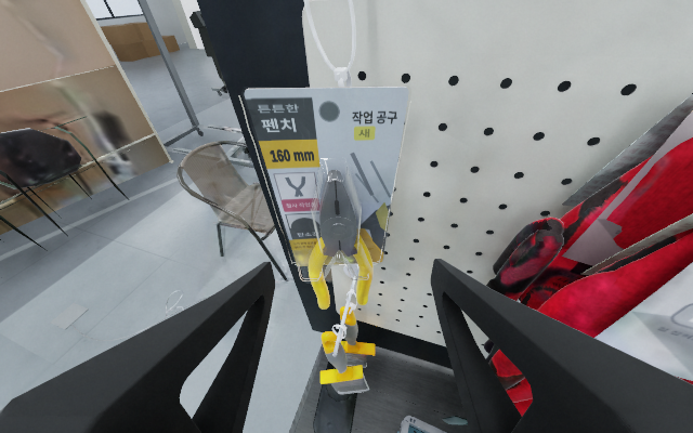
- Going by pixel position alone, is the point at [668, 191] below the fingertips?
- No.
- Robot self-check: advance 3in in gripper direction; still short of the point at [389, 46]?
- yes
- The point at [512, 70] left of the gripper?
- no
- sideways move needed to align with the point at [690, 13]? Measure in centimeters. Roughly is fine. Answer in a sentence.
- The off-center distance of the point at [690, 13] from the gripper centerline is 15cm to the right.
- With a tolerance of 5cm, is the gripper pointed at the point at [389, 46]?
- no
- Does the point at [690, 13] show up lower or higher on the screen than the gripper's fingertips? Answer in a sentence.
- The point at [690, 13] is higher in the photo.
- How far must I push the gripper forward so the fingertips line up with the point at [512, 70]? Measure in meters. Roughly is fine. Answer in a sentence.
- Along the gripper's pointing direction, the point at [512, 70] lies ahead of the fingertips by 0.08m.
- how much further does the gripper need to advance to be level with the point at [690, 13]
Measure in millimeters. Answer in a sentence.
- The approach-axis offset between the TCP and the point at [690, 13] is 54mm.
